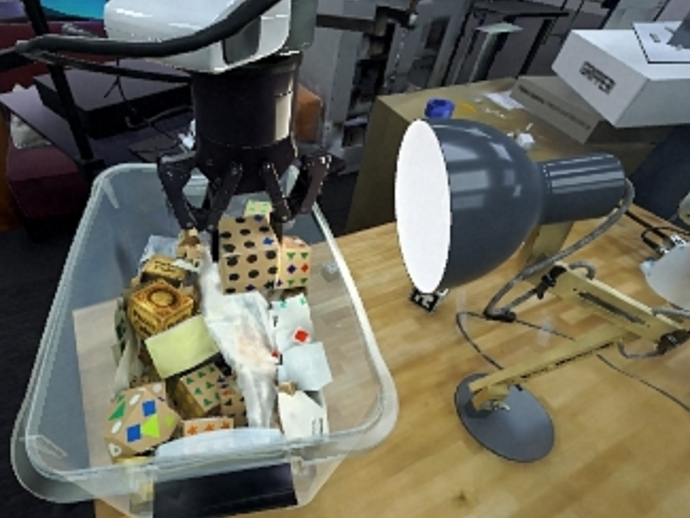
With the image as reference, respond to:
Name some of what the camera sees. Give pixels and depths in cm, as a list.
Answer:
- puzzle box (158,308): 40.0 cm
- patterned polyhedron block (145,429): 31.8 cm

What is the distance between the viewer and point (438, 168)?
0.41 metres

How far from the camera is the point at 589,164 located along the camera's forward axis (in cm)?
34.5

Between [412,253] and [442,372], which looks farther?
[442,372]

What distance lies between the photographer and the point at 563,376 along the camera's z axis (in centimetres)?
72.4

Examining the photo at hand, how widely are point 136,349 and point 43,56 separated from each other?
1.143ft

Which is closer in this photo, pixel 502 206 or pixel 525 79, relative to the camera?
pixel 502 206

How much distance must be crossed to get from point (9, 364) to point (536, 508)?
5.587 ft

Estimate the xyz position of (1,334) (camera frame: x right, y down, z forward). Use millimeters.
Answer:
(-1466, 319, 1205)

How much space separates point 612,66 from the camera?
5.143 ft

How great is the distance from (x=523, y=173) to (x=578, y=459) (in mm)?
529

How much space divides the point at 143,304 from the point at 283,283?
7.20 inches

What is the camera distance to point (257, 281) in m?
0.34

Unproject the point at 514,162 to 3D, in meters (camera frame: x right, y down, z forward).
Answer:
(0.114, -0.065, 0.298)

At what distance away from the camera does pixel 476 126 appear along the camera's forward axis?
30.8 cm

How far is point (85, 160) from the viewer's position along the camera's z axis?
34.58 inches

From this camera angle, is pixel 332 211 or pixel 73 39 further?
pixel 332 211

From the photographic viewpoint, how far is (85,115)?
95.6cm
